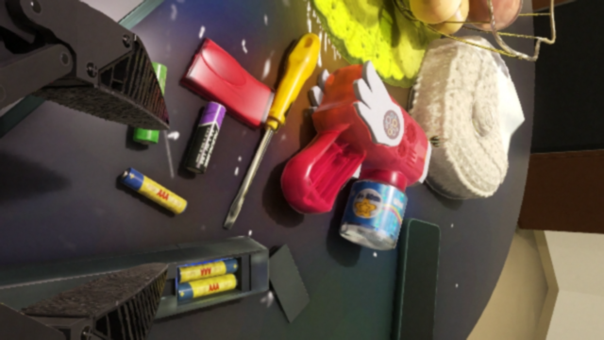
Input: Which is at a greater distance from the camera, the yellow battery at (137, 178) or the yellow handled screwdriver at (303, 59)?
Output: The yellow handled screwdriver.
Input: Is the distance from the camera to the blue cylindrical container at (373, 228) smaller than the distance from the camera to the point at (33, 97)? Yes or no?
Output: No.
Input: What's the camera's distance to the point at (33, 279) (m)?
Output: 0.194 metres.
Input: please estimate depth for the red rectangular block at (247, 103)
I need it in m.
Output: 0.305 metres.
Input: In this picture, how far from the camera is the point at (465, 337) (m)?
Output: 0.567 metres.
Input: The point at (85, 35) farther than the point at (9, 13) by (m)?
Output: 0.021 metres.
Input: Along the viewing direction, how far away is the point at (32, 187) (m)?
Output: 0.212 metres.
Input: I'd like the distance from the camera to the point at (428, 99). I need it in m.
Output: 0.466 metres.
